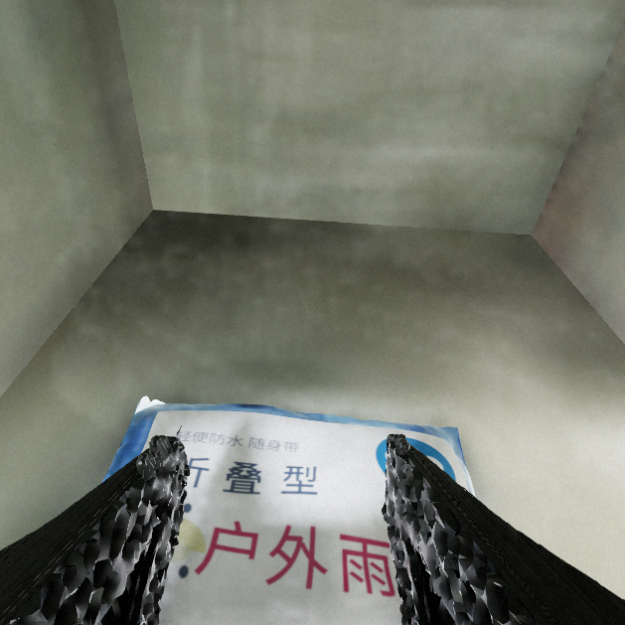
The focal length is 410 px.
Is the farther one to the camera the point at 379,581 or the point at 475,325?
the point at 475,325

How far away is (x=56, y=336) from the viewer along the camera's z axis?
19.4cm

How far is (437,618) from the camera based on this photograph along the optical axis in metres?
0.070

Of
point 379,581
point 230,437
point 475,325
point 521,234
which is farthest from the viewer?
point 521,234

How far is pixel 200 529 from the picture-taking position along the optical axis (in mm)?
104

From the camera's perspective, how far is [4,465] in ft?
0.458

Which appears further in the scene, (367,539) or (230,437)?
(230,437)

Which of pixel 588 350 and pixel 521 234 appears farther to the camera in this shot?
pixel 521 234

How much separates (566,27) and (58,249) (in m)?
0.302

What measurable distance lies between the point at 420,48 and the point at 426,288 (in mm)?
142

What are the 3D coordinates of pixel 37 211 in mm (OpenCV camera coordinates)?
(-122, -45, 180)

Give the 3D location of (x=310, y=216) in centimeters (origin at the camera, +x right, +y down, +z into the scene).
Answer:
(-0.2, -7.3, 31.4)

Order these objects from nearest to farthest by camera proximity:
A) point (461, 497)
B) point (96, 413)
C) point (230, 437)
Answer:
point (461, 497), point (230, 437), point (96, 413)

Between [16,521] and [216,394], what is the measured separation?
77 millimetres

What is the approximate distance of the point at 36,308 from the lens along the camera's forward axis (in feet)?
0.598

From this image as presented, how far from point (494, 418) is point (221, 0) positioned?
26.4 cm

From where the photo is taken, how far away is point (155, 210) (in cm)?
31.3

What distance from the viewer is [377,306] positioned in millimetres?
231

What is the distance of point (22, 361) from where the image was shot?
17.5 cm

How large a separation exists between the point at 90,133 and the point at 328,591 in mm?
239

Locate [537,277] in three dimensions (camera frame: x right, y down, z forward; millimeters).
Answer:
(144, -22, 268)

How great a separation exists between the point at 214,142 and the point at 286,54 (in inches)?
2.85

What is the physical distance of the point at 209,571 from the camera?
97 millimetres
